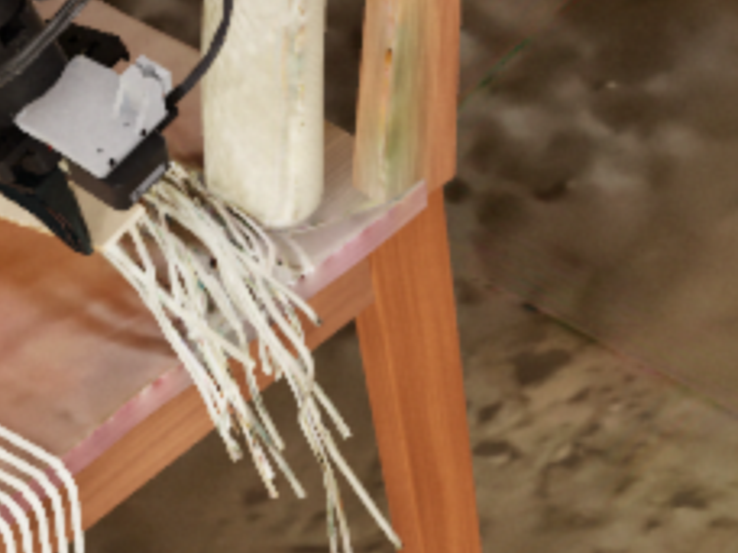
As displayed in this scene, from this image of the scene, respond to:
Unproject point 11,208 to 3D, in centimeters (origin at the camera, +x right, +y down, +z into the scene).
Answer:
(-19.4, -3.7, 326.9)

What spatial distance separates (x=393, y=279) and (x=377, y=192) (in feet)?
0.22

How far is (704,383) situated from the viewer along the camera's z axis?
394.4 cm

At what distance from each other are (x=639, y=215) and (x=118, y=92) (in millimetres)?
1030

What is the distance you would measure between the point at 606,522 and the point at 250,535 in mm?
231

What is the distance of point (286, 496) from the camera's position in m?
3.91

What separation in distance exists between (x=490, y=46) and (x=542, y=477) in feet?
1.52

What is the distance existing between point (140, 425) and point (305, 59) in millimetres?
224

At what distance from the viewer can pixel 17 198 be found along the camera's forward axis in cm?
319.9

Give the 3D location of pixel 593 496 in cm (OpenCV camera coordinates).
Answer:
(14.5, 14.1, 387.3)

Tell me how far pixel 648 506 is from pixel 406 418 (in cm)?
37.6

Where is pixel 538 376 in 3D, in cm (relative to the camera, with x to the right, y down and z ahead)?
(11.2, 6.6, 396.9)

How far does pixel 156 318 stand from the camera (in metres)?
3.30

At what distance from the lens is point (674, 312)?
4002mm

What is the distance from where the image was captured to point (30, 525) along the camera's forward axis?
3.27 m

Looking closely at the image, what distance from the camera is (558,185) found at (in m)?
4.12

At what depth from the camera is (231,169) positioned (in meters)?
3.39

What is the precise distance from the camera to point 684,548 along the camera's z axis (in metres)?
3.83
